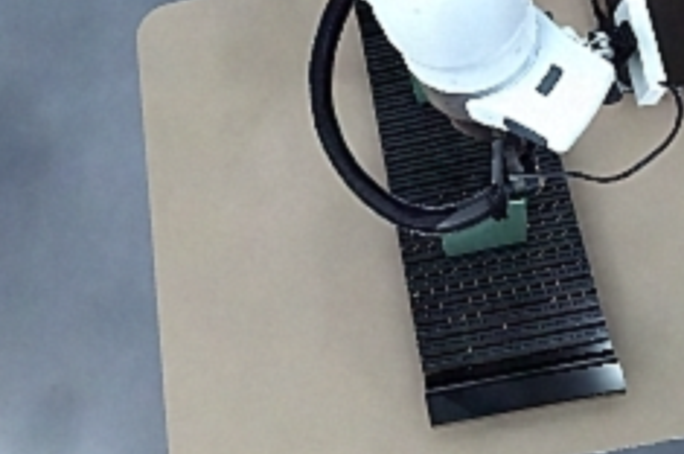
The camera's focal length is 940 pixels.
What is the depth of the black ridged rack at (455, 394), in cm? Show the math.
Real size ≈ 17.6 cm
Edges: (413, 318), (595, 285)
Apparent size = √((595 − 413)² + (318 − 285)²) = 185 px
Depth = focal length × real size / apparent size = 940 × 17.6 / 185 = 89.4 cm
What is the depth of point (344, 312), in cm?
96.0
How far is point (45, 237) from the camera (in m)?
2.076
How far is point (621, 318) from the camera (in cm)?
90.4
